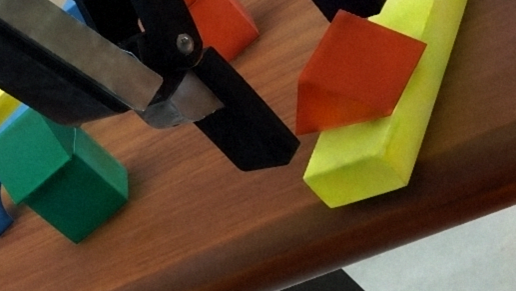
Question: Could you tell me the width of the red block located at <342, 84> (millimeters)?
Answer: ~28 mm.

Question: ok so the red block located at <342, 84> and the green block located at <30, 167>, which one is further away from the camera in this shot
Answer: The green block.

